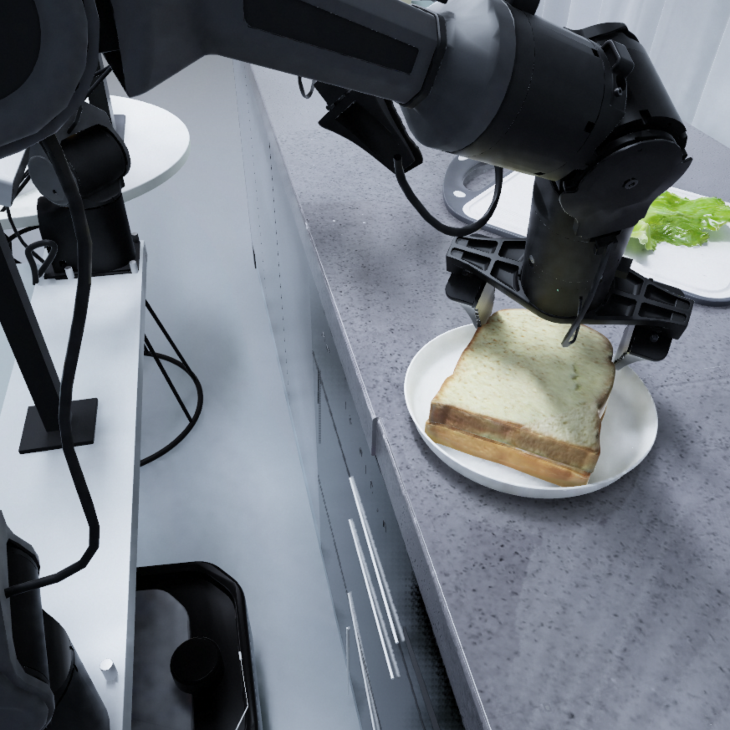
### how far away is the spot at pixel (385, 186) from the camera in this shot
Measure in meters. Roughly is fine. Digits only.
0.79

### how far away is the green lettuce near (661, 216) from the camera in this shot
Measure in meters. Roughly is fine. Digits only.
0.69

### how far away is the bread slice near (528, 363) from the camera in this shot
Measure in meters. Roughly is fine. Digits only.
0.47

